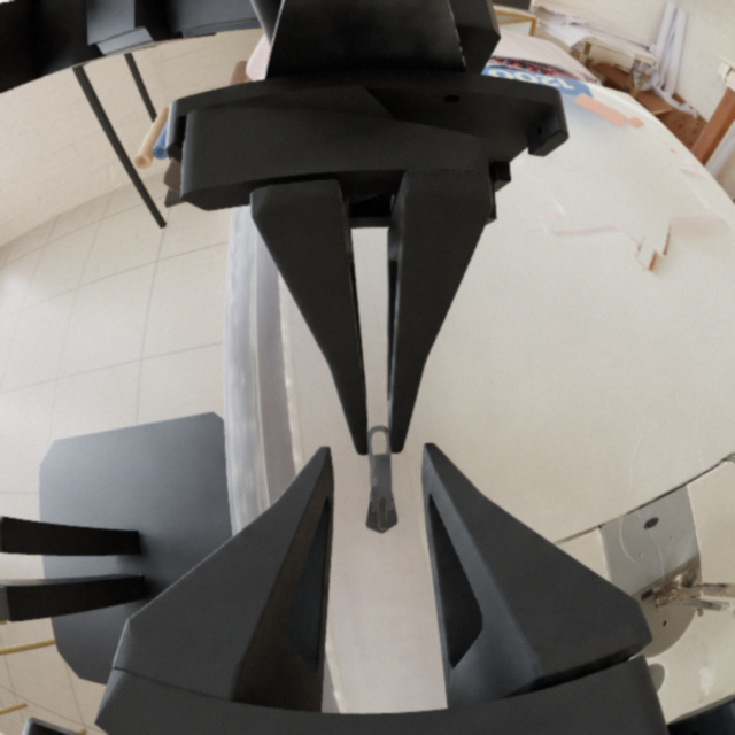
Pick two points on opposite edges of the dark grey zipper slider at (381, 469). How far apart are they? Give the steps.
Physical size ≈ 3.5 cm
Opposite edges: (381, 424), (381, 534)
Apparent size = 534 - 424 = 110 px
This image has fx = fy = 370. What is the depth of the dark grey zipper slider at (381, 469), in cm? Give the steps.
Depth = focal length · physical size / apparent size = 370 · 3.5 / 110 = 11.8 cm
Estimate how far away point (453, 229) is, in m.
0.07
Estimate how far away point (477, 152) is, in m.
0.07
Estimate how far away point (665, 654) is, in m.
0.10
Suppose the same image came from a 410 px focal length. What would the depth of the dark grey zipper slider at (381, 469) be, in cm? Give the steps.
Depth = focal length · physical size / apparent size = 410 · 3.5 / 110 = 13.0 cm
